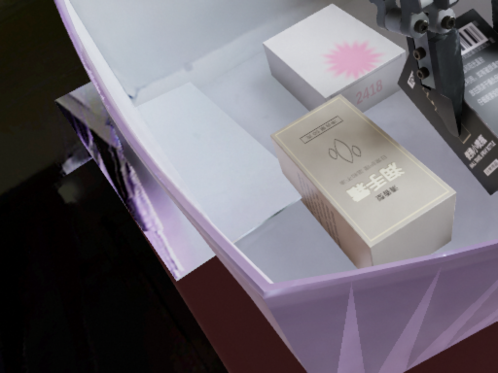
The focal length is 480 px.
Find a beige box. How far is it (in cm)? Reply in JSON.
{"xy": [389, 212], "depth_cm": 22.7}
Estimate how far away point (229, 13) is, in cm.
37.3
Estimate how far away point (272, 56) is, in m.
0.35
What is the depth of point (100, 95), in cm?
19.8
